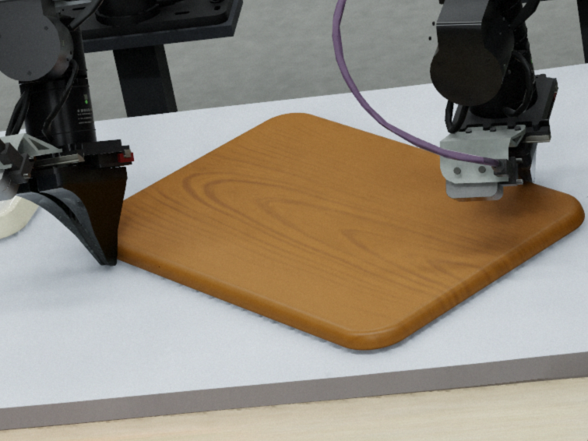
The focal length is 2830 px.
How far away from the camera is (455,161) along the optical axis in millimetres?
2226

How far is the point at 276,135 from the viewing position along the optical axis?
2518mm

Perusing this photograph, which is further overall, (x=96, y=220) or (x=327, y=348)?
(x=96, y=220)

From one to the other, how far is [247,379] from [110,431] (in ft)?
0.372

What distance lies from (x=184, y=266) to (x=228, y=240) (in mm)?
48

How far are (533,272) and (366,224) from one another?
6.32 inches

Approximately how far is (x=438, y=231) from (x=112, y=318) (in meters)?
0.275

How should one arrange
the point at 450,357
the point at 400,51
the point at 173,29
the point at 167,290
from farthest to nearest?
1. the point at 400,51
2. the point at 173,29
3. the point at 167,290
4. the point at 450,357

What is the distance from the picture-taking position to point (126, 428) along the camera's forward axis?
2.192m

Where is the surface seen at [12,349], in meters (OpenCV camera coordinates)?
(-0.227, 0.104, 2.289)

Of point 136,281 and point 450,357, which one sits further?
point 136,281

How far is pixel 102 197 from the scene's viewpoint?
2.349m

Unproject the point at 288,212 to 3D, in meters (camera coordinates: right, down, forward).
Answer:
(-0.005, -0.007, 2.381)

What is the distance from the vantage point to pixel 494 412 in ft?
6.962

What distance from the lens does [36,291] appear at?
2370mm

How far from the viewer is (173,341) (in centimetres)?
225.5

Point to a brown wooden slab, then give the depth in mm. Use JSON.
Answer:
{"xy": [303, 214], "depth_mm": 2373}

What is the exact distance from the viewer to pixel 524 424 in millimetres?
2101
